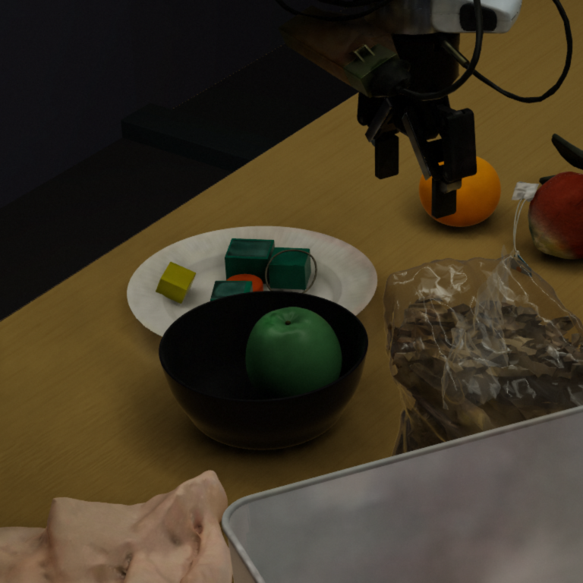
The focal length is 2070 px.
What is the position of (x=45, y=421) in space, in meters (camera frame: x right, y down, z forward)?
(-0.205, 0.108, 1.725)

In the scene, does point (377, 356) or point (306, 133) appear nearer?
point (377, 356)

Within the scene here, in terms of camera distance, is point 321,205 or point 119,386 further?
point 321,205

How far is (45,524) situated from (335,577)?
0.991 feet

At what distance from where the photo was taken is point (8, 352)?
1.822 metres

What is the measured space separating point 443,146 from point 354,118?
455 millimetres

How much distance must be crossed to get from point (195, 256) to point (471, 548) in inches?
22.88

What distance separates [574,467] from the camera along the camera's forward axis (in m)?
1.435

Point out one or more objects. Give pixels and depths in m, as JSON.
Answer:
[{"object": "yellow block", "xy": [178, 284], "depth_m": 1.867}]

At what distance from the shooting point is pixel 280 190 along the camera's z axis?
2061mm

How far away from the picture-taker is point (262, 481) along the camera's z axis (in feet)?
5.370

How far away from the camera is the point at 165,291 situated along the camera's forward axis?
1872 millimetres

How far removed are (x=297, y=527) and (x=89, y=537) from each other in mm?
221

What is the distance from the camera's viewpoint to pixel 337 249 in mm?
1919

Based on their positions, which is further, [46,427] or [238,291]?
[238,291]

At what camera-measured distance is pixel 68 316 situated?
187.0cm

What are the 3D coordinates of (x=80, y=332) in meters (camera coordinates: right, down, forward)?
(-0.188, 0.037, 1.845)

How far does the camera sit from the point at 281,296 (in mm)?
1756
